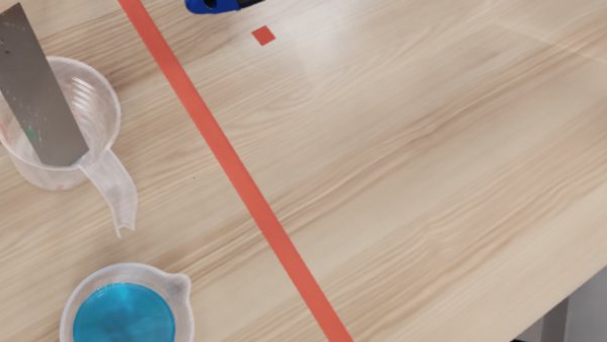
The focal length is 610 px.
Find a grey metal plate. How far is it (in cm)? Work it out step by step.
Location: (64, 142)
Opposite edges: (1, 92), (51, 68)
Apparent size = √((51 - 1)² + (92 - 68)²) = 55 px
Physical size ≈ 4.5 cm
Distance from the camera = focal length × physical size / apparent size = 610 × 4.5 / 55 = 49.9 cm
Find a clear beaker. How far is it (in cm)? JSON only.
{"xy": [111, 317], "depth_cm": 48.5}
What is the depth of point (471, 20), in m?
0.706
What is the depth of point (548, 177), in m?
0.669
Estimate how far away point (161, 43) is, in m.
0.603
